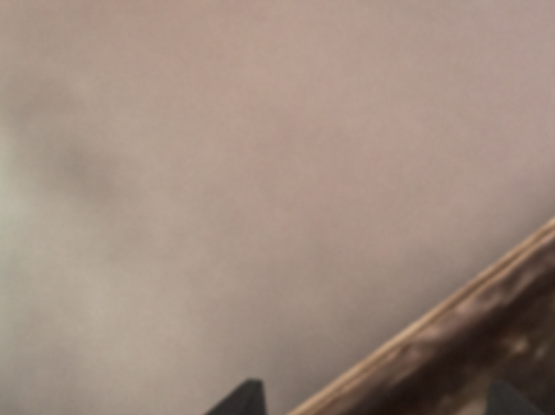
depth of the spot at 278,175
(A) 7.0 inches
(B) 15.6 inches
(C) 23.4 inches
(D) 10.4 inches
(D) 10.4 inches
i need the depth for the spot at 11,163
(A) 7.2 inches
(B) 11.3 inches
(B) 11.3 inches
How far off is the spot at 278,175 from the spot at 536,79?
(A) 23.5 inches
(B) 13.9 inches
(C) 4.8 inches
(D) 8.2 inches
(C) 4.8 inches
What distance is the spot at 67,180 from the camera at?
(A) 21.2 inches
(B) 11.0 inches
(B) 11.0 inches
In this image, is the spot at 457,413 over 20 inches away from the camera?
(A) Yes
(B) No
(B) No
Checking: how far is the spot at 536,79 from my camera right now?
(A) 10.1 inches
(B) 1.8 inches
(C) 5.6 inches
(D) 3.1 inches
(A) 10.1 inches
